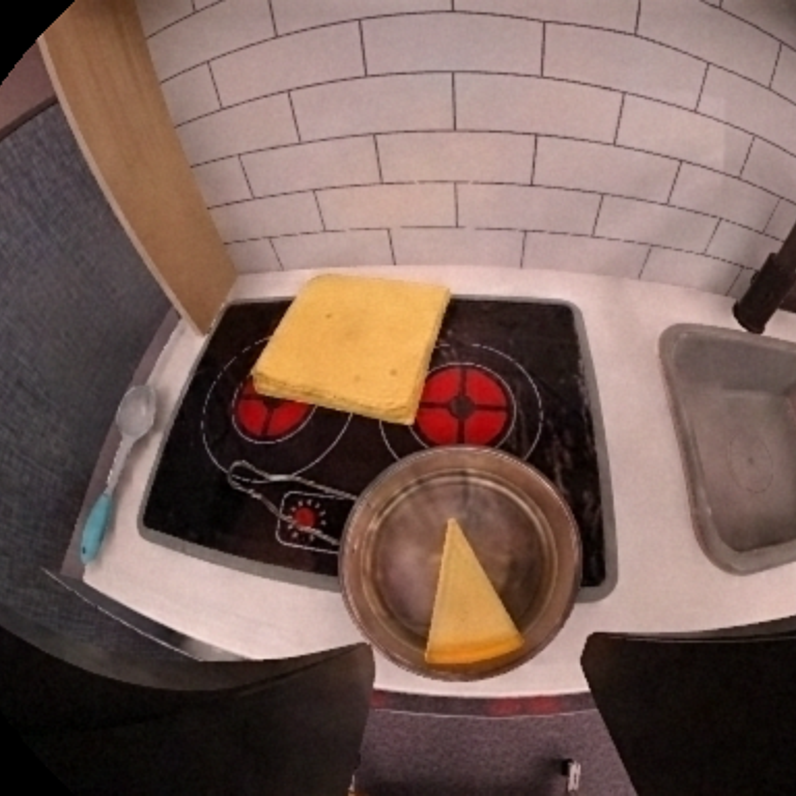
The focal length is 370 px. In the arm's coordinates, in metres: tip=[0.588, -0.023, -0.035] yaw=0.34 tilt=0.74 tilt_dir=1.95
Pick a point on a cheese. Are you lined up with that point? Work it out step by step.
Cheese: at (479, 612)
Going straight down, the gripper lands at: (473, 641)
Offset right in the picture ≈ 0.002 m
Offset up in the picture ≈ 0.010 m
Picture right, in the arm's axes = (cos(yaw), sin(yaw)) = (cos(0.34), sin(0.34)) = (0.943, 0.333)
Picture up, in the arm's axes = (-sin(yaw), cos(yaw)) = (-0.333, 0.943)
Move = offset right × picture right + offset up × picture up = 0.002 × (0.943, 0.333) + 0.010 × (-0.333, 0.943) = (-0.001, 0.010) m
Target = tip + move = (0.588, -0.023) + (-0.001, 0.010) = (0.587, -0.013) m
Distance to move = √((-0.001)² + 0.010²) = 0.010 m
Lined up (within 0.02 m)? 0.010 < 0.02, so yes
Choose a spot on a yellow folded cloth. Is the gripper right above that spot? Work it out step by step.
Yellow folded cloth: at (347, 328)
Going straight down, the gripper lands at: (473, 641)
Offset right in the picture ≈ -0.072 m
Offset up in the picture ≈ 0.172 m
Picture right, in the arm's axes = (cos(yaw), sin(yaw)) = (cos(0.34), sin(0.34)) = (0.943, 0.333)
Picture up, in the arm's axes = (-sin(yaw), cos(yaw)) = (-0.333, 0.943)
Move = offset right × picture right + offset up × picture up = -0.072 × (0.943, 0.333) + 0.172 × (-0.333, 0.943) = (-0.125, 0.138) m
Target = tip + move = (0.588, -0.023) + (-0.125, 0.138) = (0.463, 0.115) m
Distance to move = √((-0.125)² + 0.138²) = 0.186 m
Lined up (within 0.02 m)? 0.186 ≥ 0.02, so no
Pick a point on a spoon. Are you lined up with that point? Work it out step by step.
Spoon: at (141, 411)
Going straight down, the gripper lands at: (473, 641)
Offset right in the picture ≈ -0.229 m
Offset up in the picture ≈ 0.116 m
Picture right, in the arm's axes = (cos(yaw), sin(yaw)) = (cos(0.34), sin(0.34)) = (0.943, 0.333)
Picture up, in the arm's axes = (-sin(yaw), cos(yaw)) = (-0.333, 0.943)
Move = offset right × picture right + offset up × picture up = -0.229 × (0.943, 0.333) + 0.116 × (-0.333, 0.943) = (-0.255, 0.033) m
Target = tip + move = (0.588, -0.023) + (-0.255, 0.033) = (0.333, 0.010) m
Distance to move = √((-0.255)² + 0.033²) = 0.257 m
Lined up (within 0.02 m)? 0.257 ≥ 0.02, so no
